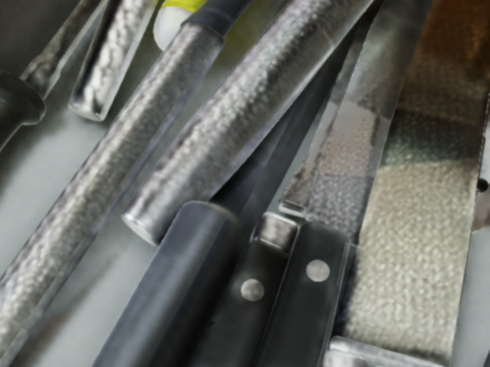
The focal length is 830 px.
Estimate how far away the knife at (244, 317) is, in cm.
27.1
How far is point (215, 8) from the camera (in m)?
0.309
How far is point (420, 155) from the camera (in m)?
0.287
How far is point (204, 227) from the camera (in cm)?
25.8
